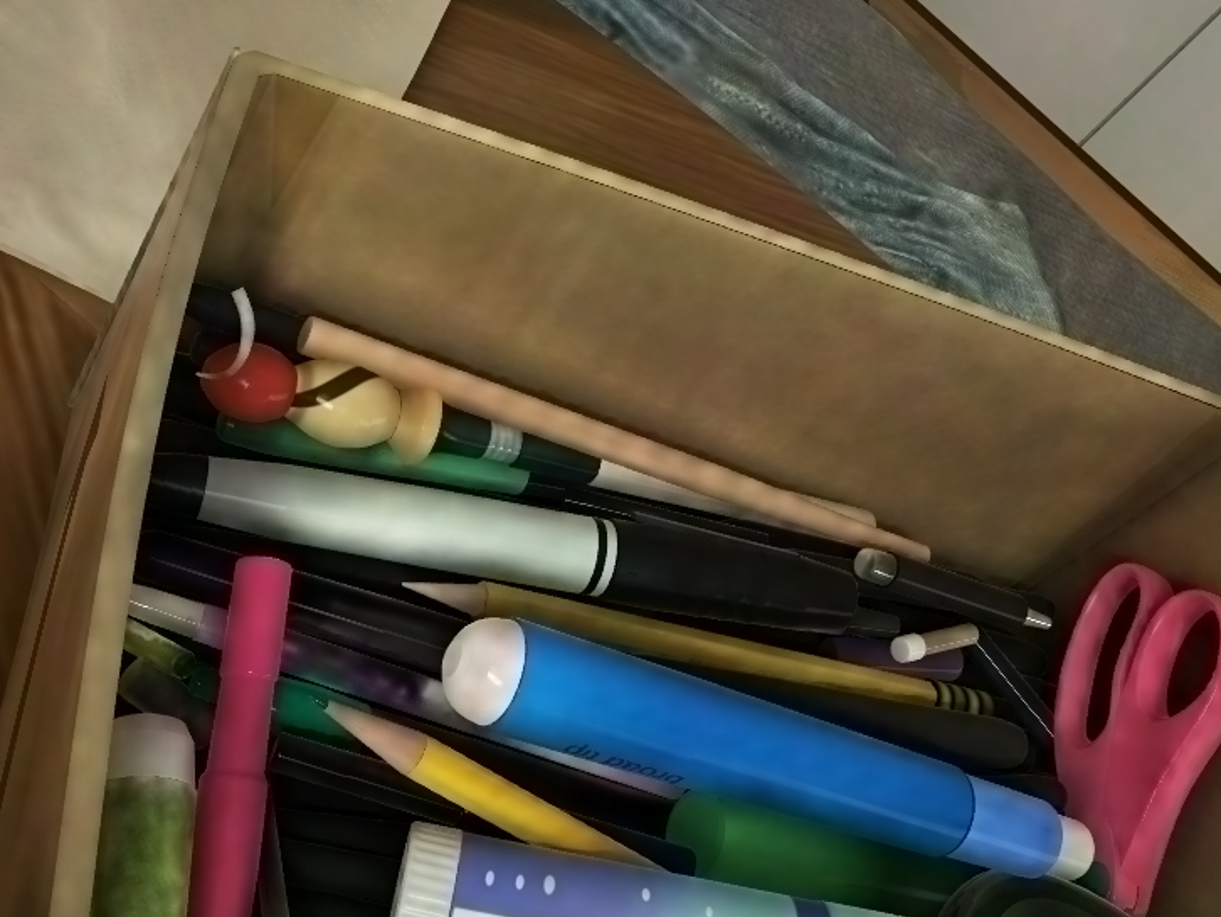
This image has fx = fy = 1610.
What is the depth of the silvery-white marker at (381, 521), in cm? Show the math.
Physical span: about 1.4 cm
Opposite edges: (375, 558), (388, 481)
Span in pixels = sqrt((388 - 375)^2 + (558 - 481)^2) = 78 px
Depth = focal length * physical span / span in pixels = 1610 * 1.4 / 78 = 28.9 cm
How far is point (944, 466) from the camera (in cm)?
34.5
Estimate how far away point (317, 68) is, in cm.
41.2
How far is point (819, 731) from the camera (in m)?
0.28
